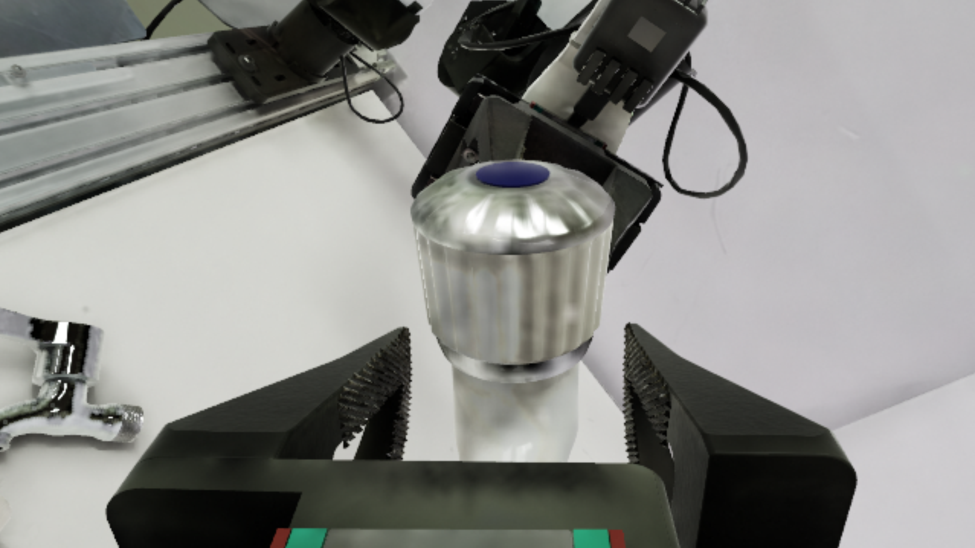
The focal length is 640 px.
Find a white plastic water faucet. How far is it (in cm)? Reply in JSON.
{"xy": [525, 280], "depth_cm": 11.2}
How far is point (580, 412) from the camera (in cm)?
83.6
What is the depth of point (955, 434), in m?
0.789
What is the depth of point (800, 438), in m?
0.087
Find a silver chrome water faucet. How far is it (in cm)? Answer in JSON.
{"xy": [60, 399], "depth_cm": 32.6}
